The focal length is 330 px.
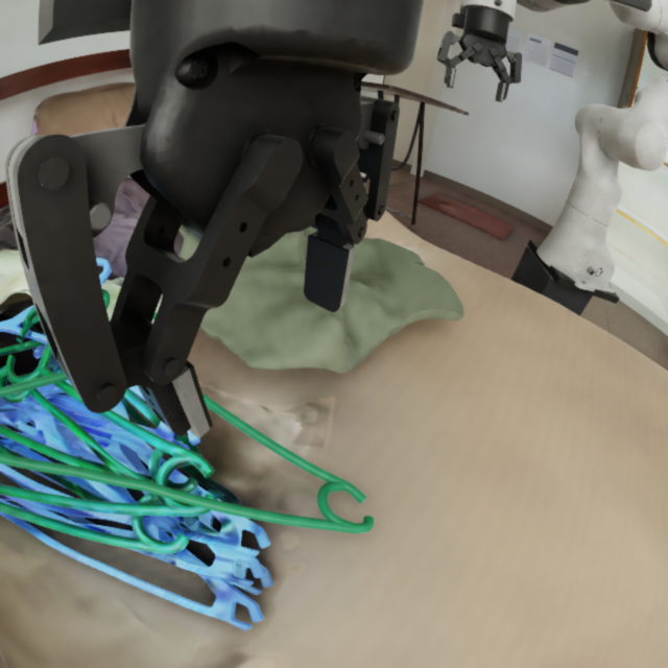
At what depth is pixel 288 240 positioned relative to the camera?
408mm

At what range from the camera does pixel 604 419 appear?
1.093 feet

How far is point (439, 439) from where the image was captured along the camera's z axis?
30.1 centimetres

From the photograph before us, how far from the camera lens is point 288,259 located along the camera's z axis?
40.7 centimetres

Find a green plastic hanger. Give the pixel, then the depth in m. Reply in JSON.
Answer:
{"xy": [360, 528], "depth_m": 0.192}

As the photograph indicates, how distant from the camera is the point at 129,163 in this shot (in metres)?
0.049

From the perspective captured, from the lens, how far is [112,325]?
0.240 feet

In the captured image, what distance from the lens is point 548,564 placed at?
0.199m

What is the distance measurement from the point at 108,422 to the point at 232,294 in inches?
7.33

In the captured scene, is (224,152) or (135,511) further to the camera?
(135,511)

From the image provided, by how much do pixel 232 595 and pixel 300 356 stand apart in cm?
19.9

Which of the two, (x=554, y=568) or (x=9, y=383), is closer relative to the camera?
(x=554, y=568)

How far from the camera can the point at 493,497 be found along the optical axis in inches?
10.03

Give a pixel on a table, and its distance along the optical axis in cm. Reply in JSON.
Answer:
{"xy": [411, 94], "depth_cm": 91.1}

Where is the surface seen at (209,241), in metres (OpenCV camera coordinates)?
(-0.027, -0.020, 0.067)

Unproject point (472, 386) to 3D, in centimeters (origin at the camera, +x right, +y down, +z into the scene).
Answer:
(16.5, 6.3, 36.3)

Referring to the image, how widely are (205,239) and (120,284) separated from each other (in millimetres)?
374

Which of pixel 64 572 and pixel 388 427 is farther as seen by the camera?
pixel 388 427

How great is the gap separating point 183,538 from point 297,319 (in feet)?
0.677
